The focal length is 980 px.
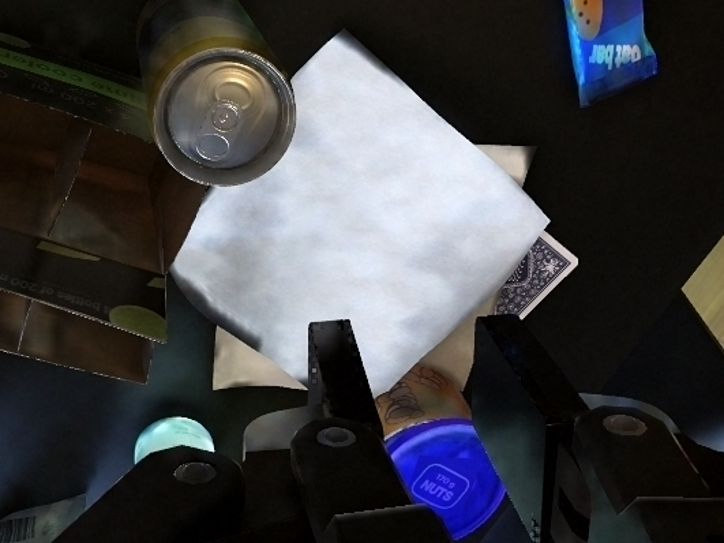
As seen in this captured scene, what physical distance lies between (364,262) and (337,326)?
0.40m

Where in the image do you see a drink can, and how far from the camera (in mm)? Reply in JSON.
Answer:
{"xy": [227, 81], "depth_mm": 359}

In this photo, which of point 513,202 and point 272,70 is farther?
point 513,202

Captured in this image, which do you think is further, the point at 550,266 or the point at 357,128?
the point at 550,266

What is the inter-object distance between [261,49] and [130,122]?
77 millimetres

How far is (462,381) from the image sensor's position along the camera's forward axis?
2.028ft

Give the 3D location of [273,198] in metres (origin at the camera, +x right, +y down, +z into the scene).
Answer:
(-0.048, -0.040, 0.528)

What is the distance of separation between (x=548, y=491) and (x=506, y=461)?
0.02m

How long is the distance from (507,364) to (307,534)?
4.7 centimetres

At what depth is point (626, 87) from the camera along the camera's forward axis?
21.26 inches

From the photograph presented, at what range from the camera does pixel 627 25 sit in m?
0.53

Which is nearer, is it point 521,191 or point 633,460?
point 633,460

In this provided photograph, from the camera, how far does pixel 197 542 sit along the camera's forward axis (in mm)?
111

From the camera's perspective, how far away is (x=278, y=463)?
0.426 ft

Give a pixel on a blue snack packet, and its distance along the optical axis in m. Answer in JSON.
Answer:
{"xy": [597, 37], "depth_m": 0.527}

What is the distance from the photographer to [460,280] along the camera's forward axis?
566 millimetres

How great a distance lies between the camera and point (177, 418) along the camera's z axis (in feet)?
1.92

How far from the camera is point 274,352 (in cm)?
56.3

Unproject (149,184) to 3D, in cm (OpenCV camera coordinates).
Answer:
(-11.4, -4.6, 51.5)
